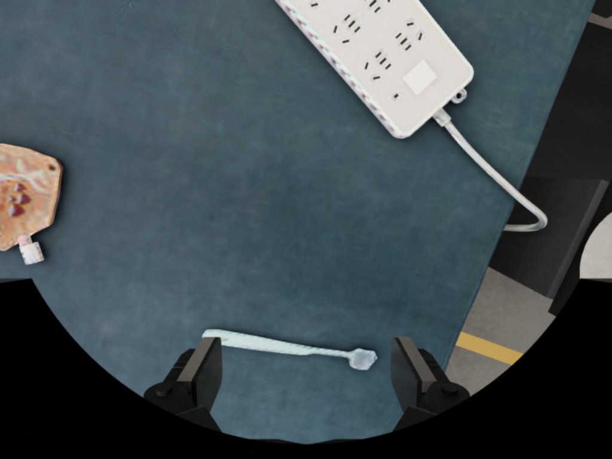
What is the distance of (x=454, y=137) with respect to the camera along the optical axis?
1.280 ft

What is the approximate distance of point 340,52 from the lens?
14.21 inches

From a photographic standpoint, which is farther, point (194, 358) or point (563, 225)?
point (563, 225)

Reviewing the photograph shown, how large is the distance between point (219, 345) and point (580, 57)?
44.54 inches

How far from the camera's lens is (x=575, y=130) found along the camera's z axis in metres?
0.950

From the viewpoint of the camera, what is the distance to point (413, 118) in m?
0.371

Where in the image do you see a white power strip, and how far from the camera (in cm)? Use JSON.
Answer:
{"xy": [403, 97], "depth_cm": 36.8}

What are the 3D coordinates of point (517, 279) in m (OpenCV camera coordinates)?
(0.271, 0.064, 0.491)

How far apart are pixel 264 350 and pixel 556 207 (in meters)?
0.390

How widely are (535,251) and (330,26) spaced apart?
360mm

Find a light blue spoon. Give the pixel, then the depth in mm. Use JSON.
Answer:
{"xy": [234, 339], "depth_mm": 429}

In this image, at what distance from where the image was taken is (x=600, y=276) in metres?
0.383

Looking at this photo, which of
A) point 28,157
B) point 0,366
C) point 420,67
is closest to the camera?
point 0,366

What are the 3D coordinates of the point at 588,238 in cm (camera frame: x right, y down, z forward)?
(30.6, 0.9, 41.5)

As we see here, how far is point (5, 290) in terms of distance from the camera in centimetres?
1.5

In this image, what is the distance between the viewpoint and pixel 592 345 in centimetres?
1.5

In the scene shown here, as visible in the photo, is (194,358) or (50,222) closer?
(194,358)

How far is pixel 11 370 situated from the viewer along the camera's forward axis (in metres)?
0.015

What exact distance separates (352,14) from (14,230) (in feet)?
1.330
